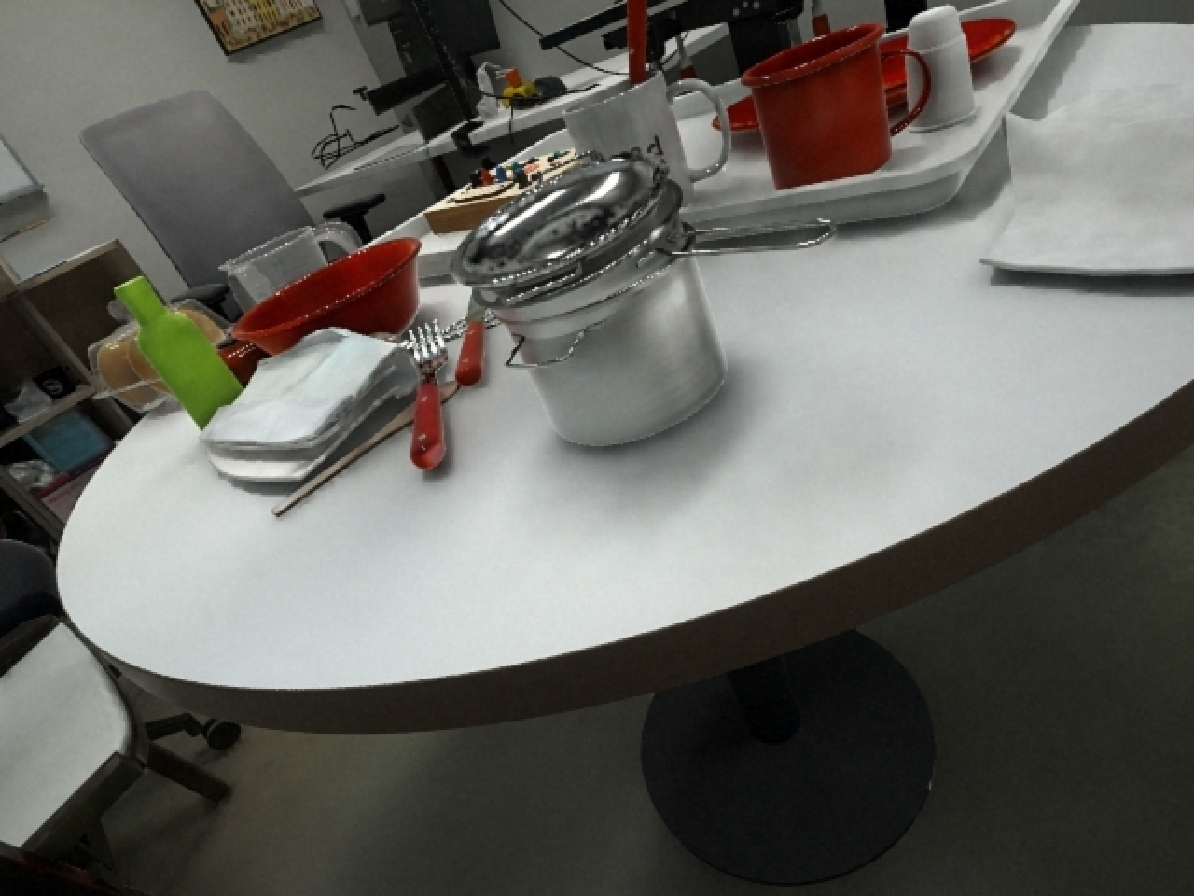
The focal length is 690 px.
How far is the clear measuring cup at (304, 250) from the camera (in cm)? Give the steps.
Physical span ≈ 10.8 cm
Opposite edges: (241, 283), (350, 227)
Span in pixels = √((350 − 241)² + (283 − 227)²) = 123 px
Depth = focal length × physical span / span in pixels = 690 × 10.8 / 123 = 60.6 cm
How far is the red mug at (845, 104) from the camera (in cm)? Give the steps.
Physical span ≈ 11.2 cm
Opposite edges: (761, 131), (930, 77)
Span in pixels = √((930 − 761)² + (131 − 77)²) = 177 px
Depth = focal length × physical span / span in pixels = 690 × 11.2 / 177 = 43.7 cm
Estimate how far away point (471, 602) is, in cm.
25.6
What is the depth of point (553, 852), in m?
0.945
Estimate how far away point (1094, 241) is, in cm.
28.5
